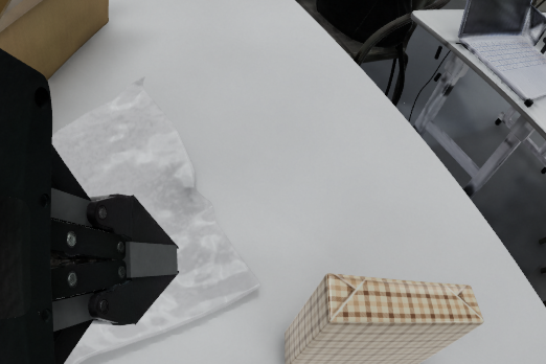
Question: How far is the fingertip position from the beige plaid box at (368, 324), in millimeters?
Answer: Around 119 mm, I'd say.

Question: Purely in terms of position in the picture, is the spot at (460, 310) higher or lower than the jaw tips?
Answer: In the picture, the spot at (460, 310) appears lower than the jaw tips.

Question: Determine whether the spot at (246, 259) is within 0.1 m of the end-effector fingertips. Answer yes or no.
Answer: no

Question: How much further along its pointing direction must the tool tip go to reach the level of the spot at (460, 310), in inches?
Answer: It's 3.7 in.

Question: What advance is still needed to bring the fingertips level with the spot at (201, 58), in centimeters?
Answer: About 26.1 cm along the axis.

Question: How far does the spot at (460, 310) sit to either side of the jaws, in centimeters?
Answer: Roughly 14.9 cm right.

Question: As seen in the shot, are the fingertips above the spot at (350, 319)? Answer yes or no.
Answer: Yes.

